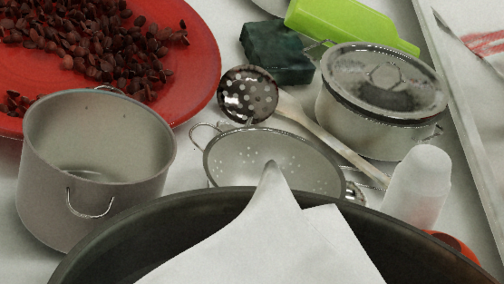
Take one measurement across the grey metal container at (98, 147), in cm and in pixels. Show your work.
Physical size: about 10.4 cm
Opposite edges: (15, 199), (156, 113)
Apparent size = sqrt((156 - 15)^2 + (199 - 113)^2) = 165 px
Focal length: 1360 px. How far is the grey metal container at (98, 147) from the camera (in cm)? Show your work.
Distance = focal length * physical size / apparent size = 1360 * 10.4 / 165 = 85.7 cm
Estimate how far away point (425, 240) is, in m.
0.844
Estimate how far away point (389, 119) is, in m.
1.040
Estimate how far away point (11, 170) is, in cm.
89.1
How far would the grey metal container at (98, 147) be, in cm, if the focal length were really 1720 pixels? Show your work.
Distance = focal length * physical size / apparent size = 1720 * 10.4 / 165 = 108.4 cm
